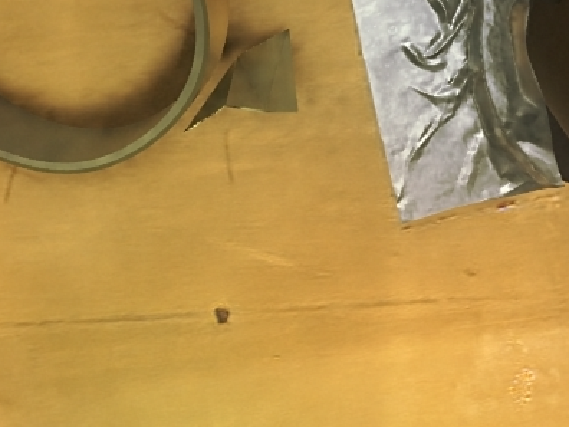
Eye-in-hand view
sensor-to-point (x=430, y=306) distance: 29.2 cm
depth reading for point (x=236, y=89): 23.1 cm
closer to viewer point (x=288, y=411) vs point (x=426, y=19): point (x=426, y=19)
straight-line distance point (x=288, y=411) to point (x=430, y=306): 6.1 cm
